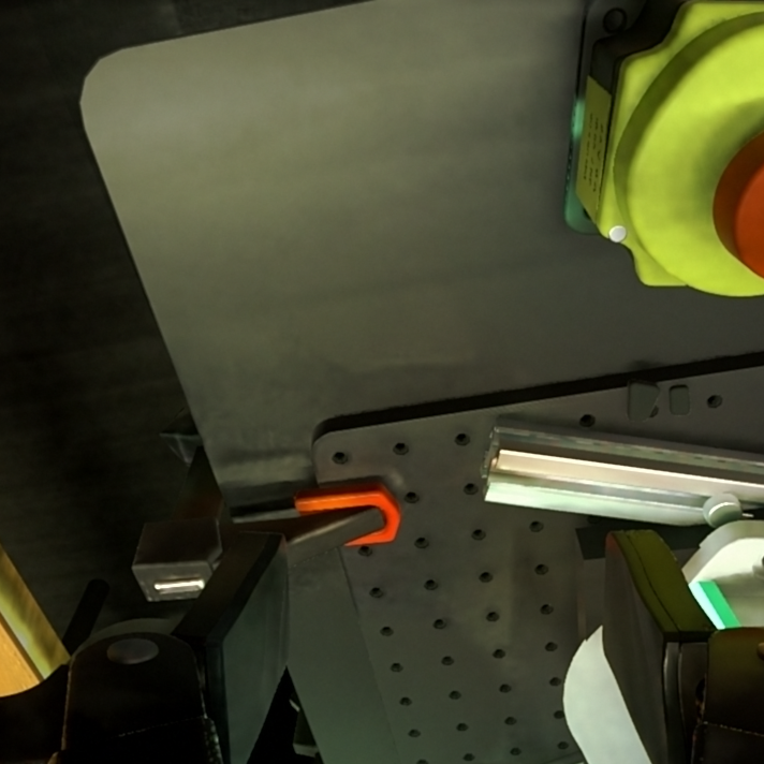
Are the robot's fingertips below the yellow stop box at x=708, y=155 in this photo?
Yes.
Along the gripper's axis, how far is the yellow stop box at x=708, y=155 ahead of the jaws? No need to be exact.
Estimated 0.11 meters.
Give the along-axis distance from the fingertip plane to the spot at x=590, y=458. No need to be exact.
0.17 meters or so.
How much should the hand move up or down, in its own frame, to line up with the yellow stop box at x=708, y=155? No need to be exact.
You'd move 0.08 meters up.
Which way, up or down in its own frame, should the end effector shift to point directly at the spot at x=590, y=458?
The gripper should go down.
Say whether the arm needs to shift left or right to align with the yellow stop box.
Looks like right.
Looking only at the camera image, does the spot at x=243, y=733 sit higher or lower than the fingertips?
The spot at x=243, y=733 is lower in the camera image.
